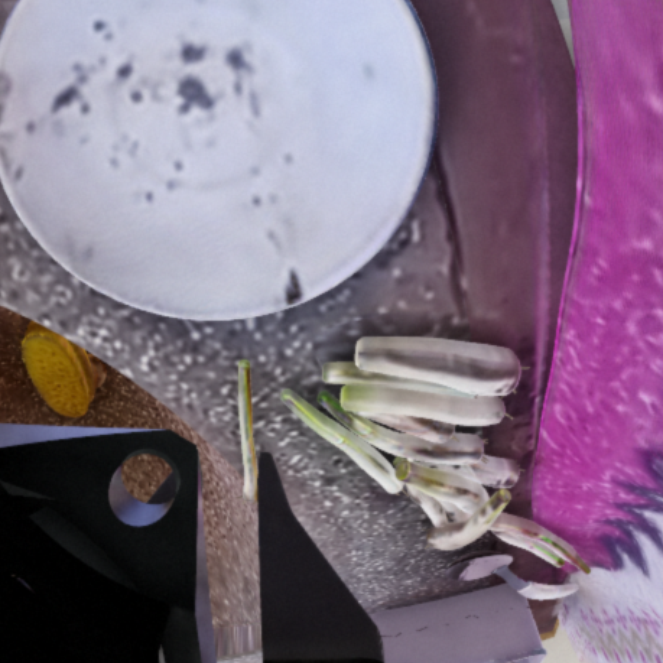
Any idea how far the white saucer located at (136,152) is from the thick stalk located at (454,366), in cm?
11.2
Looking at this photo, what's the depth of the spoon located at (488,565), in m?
0.266
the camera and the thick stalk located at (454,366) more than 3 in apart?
yes
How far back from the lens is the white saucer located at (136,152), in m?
0.111
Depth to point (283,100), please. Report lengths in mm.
107
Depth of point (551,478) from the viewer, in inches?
7.9
